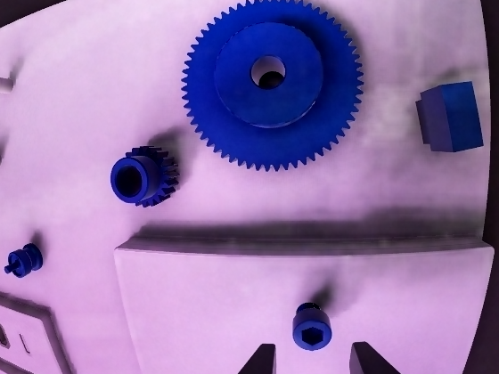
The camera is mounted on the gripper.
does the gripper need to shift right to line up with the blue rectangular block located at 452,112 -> yes
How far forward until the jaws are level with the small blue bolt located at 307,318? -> approximately 1.2 cm
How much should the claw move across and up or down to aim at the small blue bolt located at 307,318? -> left 0.1 cm / up 0.6 cm
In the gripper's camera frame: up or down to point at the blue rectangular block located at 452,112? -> up
